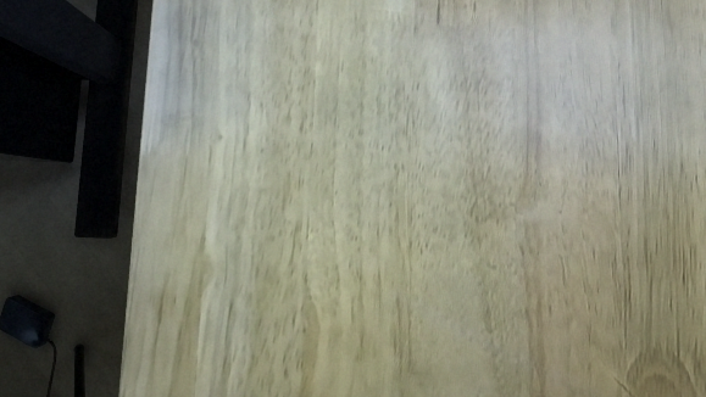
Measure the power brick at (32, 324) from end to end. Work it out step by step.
True span ≈ 8.6 cm
Edges: (2, 309), (49, 333)
Span in pixels = sqrt((49 - 2)^2 + (333 - 309)^2) = 53 px
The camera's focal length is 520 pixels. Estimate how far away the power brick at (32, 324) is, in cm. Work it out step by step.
Distance from the camera = focal length * true span / span in pixels = 520 * 8.6 / 53 = 84.4 cm
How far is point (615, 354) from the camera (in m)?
0.25
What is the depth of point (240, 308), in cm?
25.4
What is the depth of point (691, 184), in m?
0.26
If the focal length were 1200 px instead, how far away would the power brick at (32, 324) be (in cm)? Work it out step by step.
Distance from the camera = focal length * true span / span in pixels = 1200 * 8.6 / 53 = 194.7 cm
